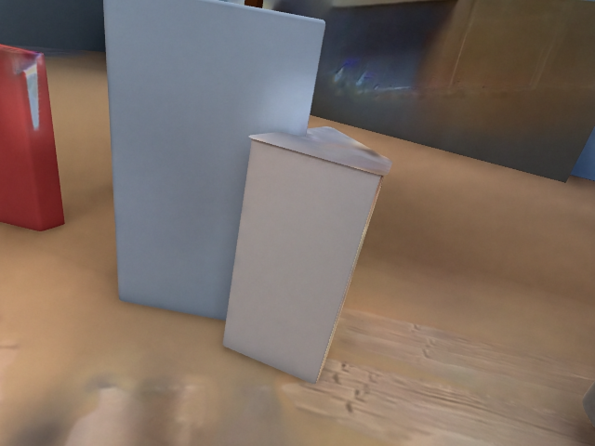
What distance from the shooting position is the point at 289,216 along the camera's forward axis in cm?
37.8

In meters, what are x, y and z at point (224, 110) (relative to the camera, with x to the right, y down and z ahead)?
(-0.081, -0.126, 0.404)

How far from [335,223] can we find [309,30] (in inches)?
7.72

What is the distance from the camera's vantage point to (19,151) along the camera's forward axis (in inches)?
23.39

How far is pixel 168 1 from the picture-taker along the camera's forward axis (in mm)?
364

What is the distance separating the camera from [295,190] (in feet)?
1.20

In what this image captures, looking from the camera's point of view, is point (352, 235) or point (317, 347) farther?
point (317, 347)

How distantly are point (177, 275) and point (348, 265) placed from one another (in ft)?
0.83

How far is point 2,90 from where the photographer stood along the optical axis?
55.5cm

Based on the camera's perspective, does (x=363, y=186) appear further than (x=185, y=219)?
No

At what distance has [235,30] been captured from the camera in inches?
14.56

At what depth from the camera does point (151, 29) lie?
1.233 ft

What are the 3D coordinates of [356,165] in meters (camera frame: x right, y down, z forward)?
(0.056, -0.054, 0.342)

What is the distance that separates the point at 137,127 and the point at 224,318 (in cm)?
28.2

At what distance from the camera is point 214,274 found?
0.50 m

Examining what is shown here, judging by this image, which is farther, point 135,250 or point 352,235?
point 135,250

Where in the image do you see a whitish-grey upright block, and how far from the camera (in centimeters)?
(267, 320), 43.9 centimeters

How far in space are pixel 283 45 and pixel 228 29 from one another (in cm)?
5.8
